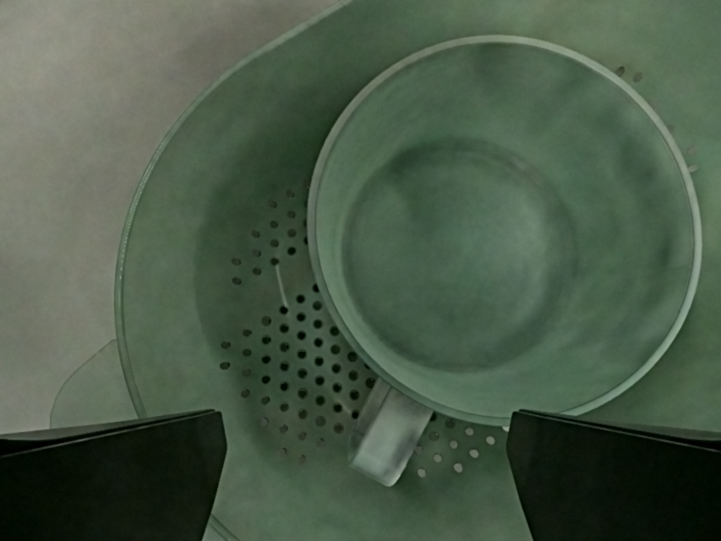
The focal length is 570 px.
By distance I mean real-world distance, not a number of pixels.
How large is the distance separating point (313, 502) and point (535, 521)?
12.7 centimetres

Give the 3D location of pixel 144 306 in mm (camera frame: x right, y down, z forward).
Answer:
(-69, 11, 182)

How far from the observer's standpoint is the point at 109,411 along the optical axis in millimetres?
161

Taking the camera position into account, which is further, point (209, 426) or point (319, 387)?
point (319, 387)

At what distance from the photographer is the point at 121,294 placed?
166 millimetres

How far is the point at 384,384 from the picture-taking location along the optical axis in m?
0.229

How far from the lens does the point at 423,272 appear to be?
26.0cm

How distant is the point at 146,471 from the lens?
8.1 centimetres

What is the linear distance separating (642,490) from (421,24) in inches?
7.95

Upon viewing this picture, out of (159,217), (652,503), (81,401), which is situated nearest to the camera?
(652,503)

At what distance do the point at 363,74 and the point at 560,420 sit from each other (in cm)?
17.4

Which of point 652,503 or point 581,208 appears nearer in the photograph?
point 652,503

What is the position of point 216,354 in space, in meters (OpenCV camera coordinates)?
(-0.058, 0.034, 0.231)

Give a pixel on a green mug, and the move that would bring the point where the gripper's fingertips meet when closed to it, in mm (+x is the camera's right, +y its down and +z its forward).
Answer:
(581, 223), offset (96, -54, 130)

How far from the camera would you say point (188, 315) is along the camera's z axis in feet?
0.717

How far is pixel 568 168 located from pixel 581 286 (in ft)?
0.169

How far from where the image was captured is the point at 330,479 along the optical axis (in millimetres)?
230

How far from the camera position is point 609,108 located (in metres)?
0.199
